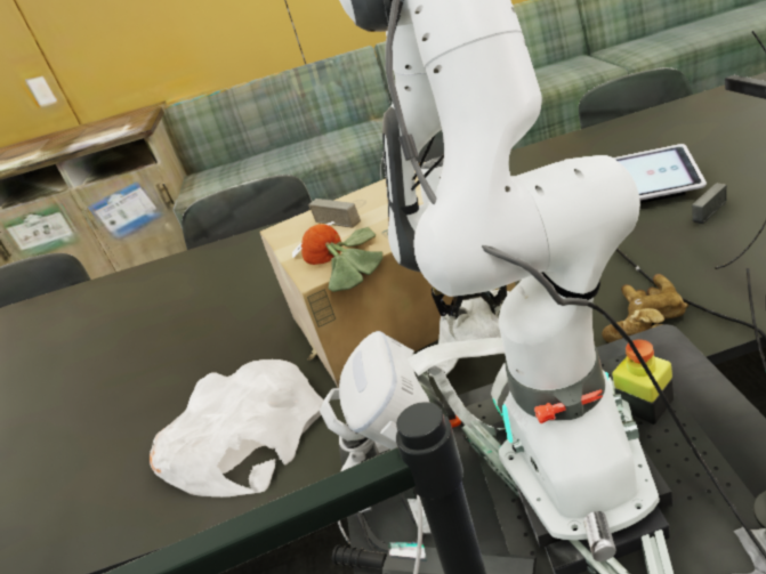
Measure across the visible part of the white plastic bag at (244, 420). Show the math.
Physical size ≈ 32.1 cm
Edges: (189, 492), (290, 362)
Apparent size = √((290 - 189)² + (492 - 362)²) = 165 px
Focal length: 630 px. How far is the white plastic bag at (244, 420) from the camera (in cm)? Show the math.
Depth = focal length · physical size / apparent size = 630 · 32.1 / 165 = 122.6 cm
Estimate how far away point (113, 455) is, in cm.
133.2
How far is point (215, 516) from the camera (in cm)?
113.3
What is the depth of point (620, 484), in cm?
72.5
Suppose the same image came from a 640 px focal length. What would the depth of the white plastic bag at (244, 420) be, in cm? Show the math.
Depth = focal length · physical size / apparent size = 640 · 32.1 / 165 = 124.5 cm
